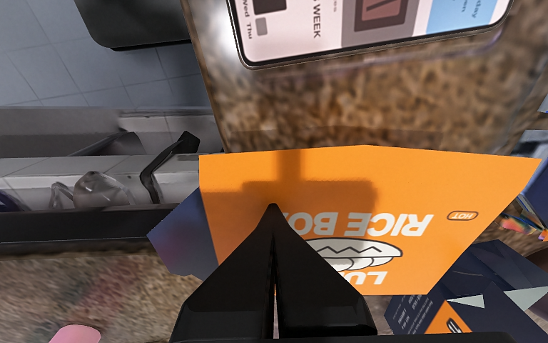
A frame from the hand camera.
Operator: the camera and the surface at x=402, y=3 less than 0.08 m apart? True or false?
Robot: False
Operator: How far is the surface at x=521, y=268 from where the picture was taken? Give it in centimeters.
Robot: Approx. 20.4 cm
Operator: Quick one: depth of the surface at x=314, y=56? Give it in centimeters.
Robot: Approx. 12.3 cm
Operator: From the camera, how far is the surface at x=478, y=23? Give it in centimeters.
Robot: Approx. 11.7 cm
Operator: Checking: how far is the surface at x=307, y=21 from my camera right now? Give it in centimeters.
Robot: Approx. 11.3 cm
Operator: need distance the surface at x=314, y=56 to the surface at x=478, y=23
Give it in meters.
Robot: Approx. 0.101 m
